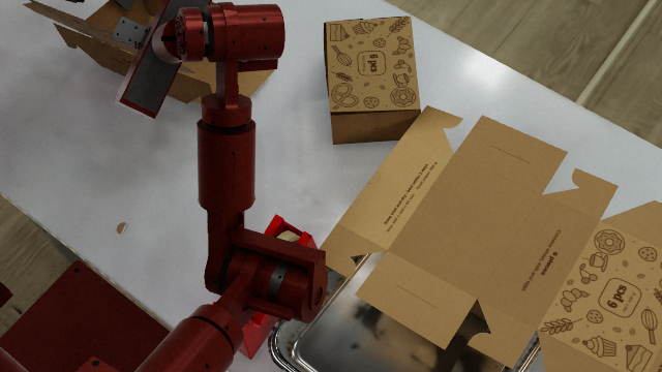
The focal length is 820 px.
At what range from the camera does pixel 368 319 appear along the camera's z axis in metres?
1.04

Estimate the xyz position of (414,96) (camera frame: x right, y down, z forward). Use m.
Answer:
(0.113, -0.122, 1.112)

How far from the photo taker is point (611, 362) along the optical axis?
0.89 metres

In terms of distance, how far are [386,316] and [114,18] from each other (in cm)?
61.6

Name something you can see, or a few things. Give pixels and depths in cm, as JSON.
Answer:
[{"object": "closed brown printed box", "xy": [384, 49], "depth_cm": 115.4}]

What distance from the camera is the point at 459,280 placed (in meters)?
0.97

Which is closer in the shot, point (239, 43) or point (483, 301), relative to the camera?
point (239, 43)

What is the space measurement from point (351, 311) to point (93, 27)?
0.49 metres

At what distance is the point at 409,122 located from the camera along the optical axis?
1126mm

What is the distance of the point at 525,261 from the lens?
0.97 m

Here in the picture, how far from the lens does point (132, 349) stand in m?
1.59

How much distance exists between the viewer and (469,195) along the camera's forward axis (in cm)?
102.5

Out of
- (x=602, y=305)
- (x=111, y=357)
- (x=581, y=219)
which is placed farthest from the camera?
(x=111, y=357)

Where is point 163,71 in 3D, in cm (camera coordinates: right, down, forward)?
(-18.5, -12.6, 90.3)

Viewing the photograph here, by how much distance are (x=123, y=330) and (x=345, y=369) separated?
74.5cm

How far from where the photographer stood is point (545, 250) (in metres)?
0.97

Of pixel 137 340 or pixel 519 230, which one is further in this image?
pixel 137 340

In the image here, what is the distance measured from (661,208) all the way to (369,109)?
38.9cm
